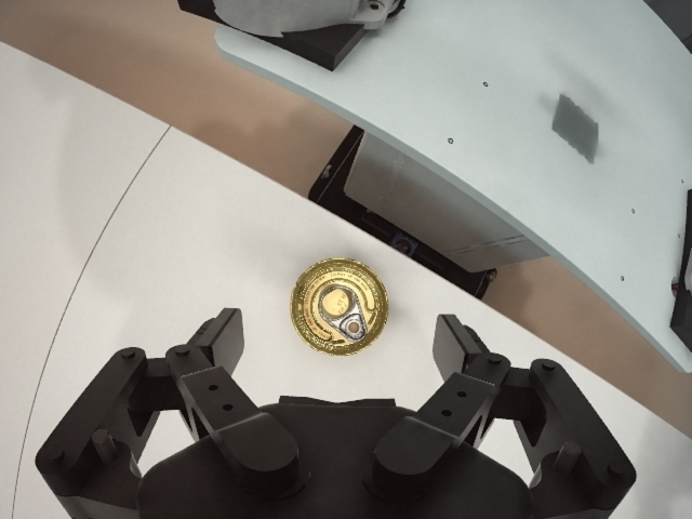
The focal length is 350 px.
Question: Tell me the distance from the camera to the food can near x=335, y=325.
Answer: It's about 18.1 centimetres away.

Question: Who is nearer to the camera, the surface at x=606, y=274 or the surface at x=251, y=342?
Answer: I'd say the surface at x=251, y=342.

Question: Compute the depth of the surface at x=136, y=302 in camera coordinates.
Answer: Roughly 20.2 centimetres from the viewpoint.

